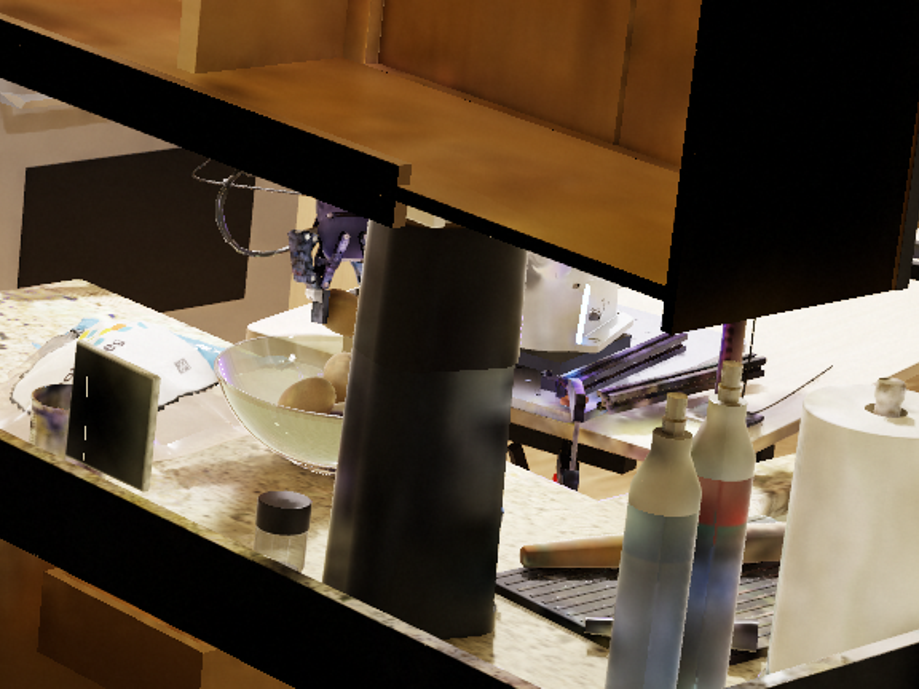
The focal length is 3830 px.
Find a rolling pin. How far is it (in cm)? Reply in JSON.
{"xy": [589, 552], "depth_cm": 396.2}
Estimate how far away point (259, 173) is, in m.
3.56
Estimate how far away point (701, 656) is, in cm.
354.7
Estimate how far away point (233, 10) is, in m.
3.77
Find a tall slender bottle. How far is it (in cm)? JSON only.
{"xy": [646, 598], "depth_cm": 341.0}
